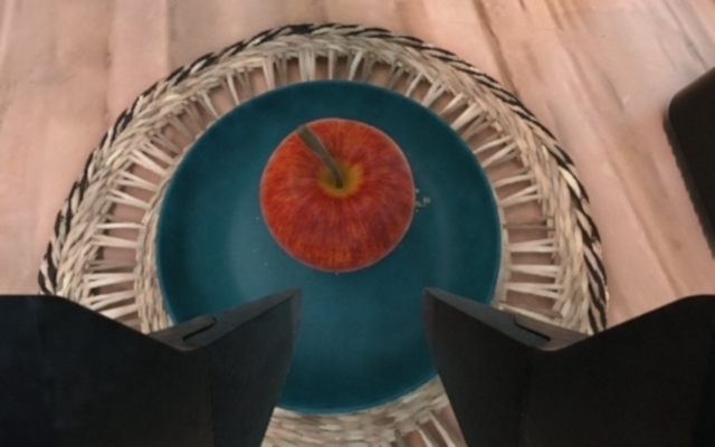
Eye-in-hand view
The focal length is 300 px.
ok so the point at (193, 393) and the round woven placemat at (569, 251), which one is further away from the camera in this shot
Answer: The round woven placemat at (569, 251)
From the camera's point of view, is the red apple at (332, 186) more than 8 centimetres away?
Answer: Yes
Estimate the true distance between the round woven placemat at (569, 251) and the red apple at (332, 186). Give it in cm. No need to be exact.
Answer: Approximately 18 centimetres
how far away is the point at (446, 283) from the camera in this shot
Give it in cm. No need to be exact.
Answer: Approximately 19 centimetres
What's the distance from my viewpoint to the point at (446, 188), in cm? No need to be exact.
Answer: Approximately 21 centimetres
What is the depth value of the point at (250, 178), in cm? No need to be exact.
Answer: Approximately 21 centimetres
Estimate the distance from the camera to the point at (332, 376). Give it in cm. No need to be exact.
Answer: Approximately 17 centimetres
